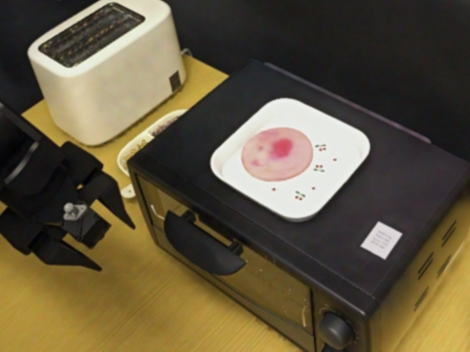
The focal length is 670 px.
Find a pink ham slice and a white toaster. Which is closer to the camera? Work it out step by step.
Pink ham slice: pixel (274, 147), depth ~ 78.3 cm
White toaster: pixel (111, 71), depth ~ 101.7 cm
Compare the depths: 78.3 < 101.7
Closer: pink ham slice
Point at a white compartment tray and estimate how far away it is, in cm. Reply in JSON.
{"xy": [123, 154], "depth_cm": 105.2}
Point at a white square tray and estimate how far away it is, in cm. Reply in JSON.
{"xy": [338, 162], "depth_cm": 76.4}
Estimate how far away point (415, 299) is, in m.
0.74
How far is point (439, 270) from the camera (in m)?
0.78
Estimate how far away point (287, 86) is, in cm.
86.5
